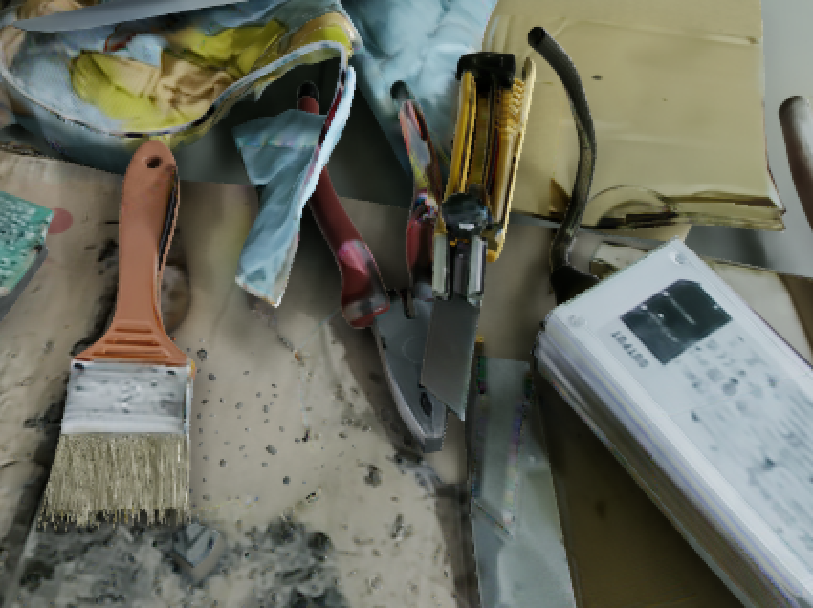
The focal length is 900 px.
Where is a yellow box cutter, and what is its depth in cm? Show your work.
Pixel: (456, 259)
Endpoints: (434, 227), (502, 239)
Apparent size = sqrt((502 - 434)^2 + (239 - 227)^2) = 69 px
Actual size: about 2.6 cm
Distance = focal length * actual size / apparent size = 900 * 2.6 / 69 = 33.9 cm
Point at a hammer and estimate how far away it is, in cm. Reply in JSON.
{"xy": [806, 159], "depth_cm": 39.5}
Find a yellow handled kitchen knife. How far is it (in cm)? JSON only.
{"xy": [146, 6], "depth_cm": 35.4}
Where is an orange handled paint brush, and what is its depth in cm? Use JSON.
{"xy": [136, 457], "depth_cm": 29.5}
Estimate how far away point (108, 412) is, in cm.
29.9
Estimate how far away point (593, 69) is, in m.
0.413
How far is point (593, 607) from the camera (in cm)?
30.7
